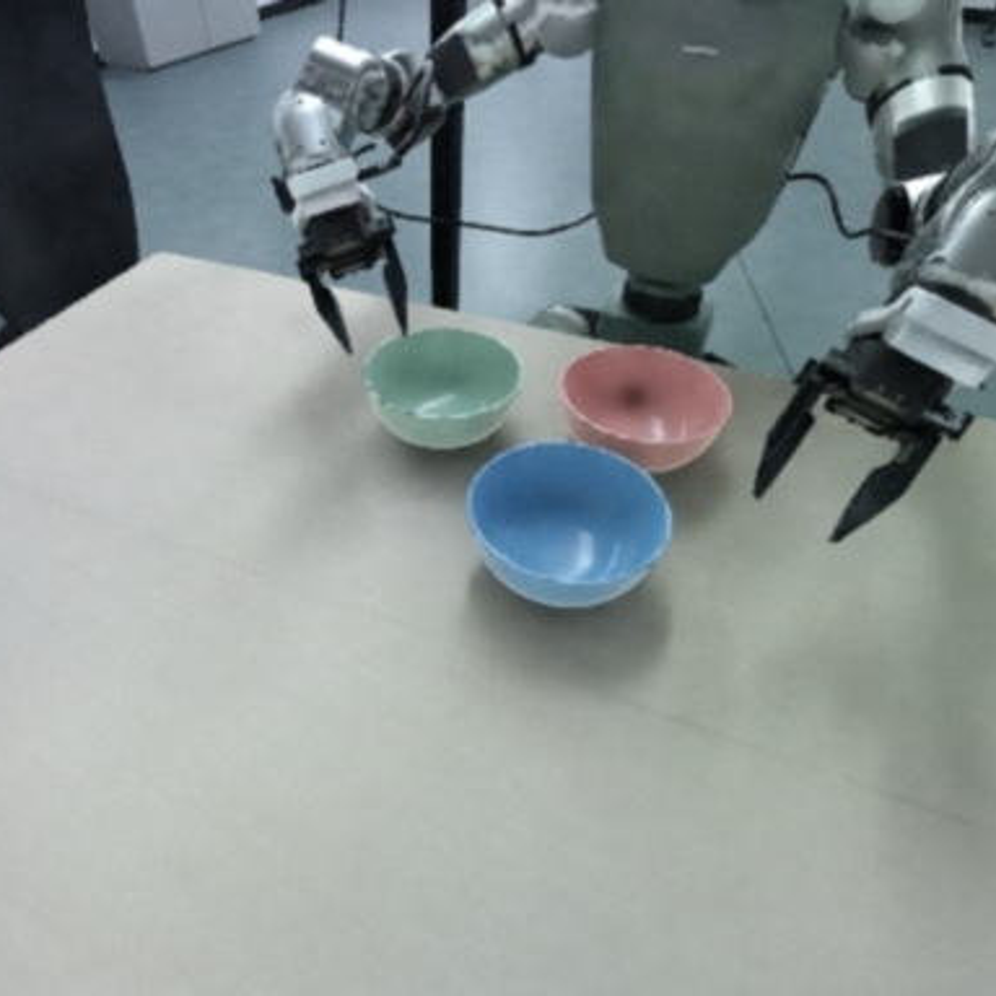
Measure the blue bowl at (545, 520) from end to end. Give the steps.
Real size ≈ 13.0 cm
Endpoints: (472, 523), (671, 523)
Size in the image = 671 − 472 = 199 px
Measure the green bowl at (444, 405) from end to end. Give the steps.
Real size ≈ 13.0 cm
Endpoints: (365, 387), (520, 387)
Size in the image = 520 − 365 = 155 px
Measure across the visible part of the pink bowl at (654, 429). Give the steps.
Real size ≈ 13.3 cm
Endpoints: (563, 370), (716, 435)
Size in the image = √((716 − 563)² + (435 − 370)²) = 166 px
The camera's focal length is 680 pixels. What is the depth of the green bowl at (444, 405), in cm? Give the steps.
Depth = focal length × real size ÷ size in the image = 680 × 13.0 ÷ 155 = 57.0 cm
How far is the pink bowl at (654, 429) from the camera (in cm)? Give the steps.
Depth = focal length × real size ÷ size in the image = 680 × 13.3 ÷ 166 = 54.5 cm
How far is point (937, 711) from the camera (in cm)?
40.5
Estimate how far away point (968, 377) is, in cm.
30.7
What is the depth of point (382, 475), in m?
0.559
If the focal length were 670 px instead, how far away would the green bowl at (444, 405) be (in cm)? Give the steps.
Depth = focal length × real size ÷ size in the image = 670 × 13.0 ÷ 155 = 56.2 cm
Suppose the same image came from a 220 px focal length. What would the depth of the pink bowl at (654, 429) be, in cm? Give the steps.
Depth = focal length × real size ÷ size in the image = 220 × 13.3 ÷ 166 = 17.6 cm
